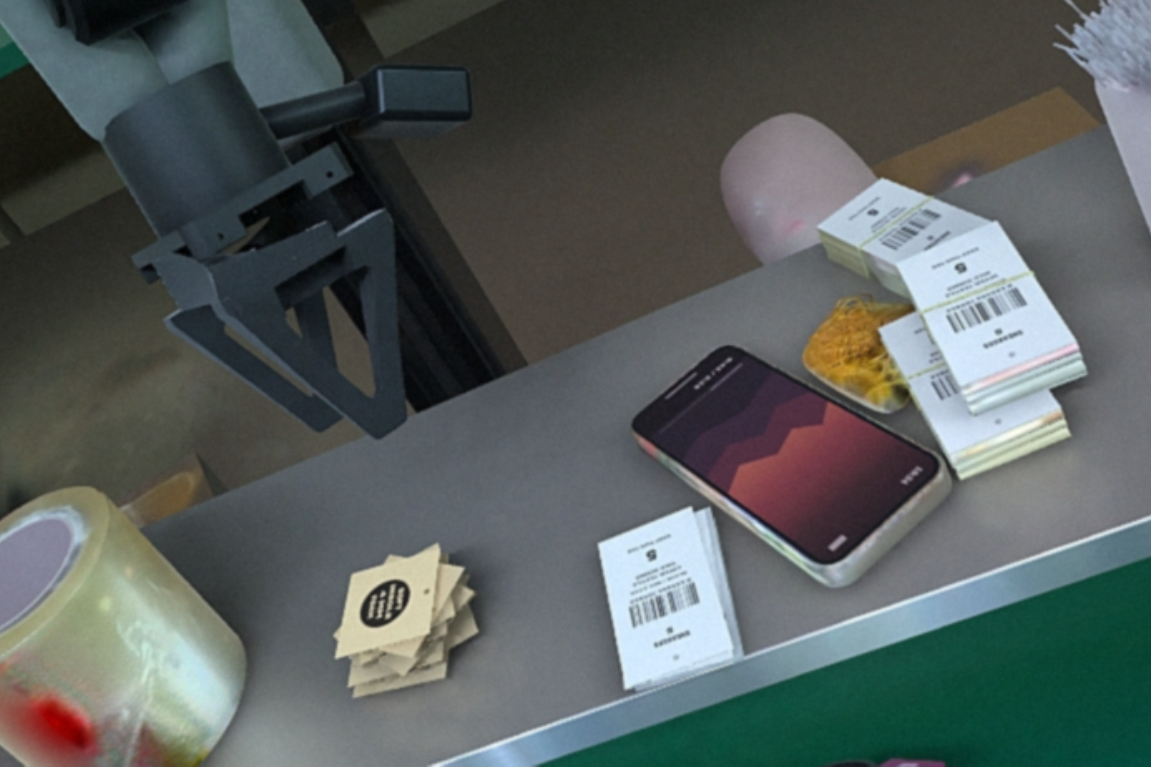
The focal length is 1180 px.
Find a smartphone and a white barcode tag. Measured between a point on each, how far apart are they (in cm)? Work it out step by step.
Smartphone: pixel (834, 497), depth ~ 48.8 cm
White barcode tag: pixel (643, 605), depth ~ 49.7 cm
Difference in the image plane ~ 9.1 cm
Depth difference = 49.7 - 48.8 = 0.9 cm
Total distance = sqrt(difference in the image plane**2 + depth difference**2) = sqrt(9.1**2 + 0.9**2) = 9.1 cm
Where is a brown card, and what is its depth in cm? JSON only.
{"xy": [406, 586], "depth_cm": 54.0}
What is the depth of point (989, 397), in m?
0.473
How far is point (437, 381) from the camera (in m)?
1.149
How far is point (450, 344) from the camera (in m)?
1.126
